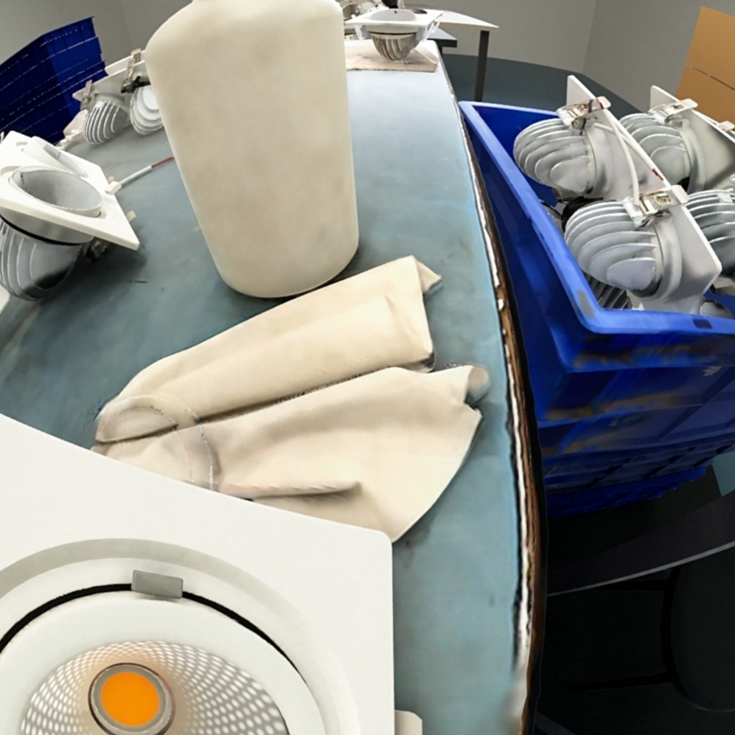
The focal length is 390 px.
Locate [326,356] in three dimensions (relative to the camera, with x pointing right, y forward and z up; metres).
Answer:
(-0.020, 0.194, 0.006)

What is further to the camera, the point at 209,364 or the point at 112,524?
the point at 209,364

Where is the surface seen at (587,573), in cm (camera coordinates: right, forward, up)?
(31.7, 45.0, -29.4)

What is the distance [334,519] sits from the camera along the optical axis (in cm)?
14.8

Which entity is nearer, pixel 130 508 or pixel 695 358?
pixel 130 508

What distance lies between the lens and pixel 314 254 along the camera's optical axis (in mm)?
212

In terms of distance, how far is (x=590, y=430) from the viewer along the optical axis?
41.2 cm

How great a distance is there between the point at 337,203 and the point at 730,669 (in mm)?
763

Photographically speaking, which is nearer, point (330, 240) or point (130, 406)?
point (130, 406)

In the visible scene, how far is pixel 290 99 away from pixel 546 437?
41.2 cm

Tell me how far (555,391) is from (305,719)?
12.72 inches

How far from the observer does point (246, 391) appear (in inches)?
7.25

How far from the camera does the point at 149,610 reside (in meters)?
0.063

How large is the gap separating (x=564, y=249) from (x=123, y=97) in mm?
764

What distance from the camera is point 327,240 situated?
0.692 feet

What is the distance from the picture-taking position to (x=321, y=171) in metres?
0.177

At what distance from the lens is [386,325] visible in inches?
7.89
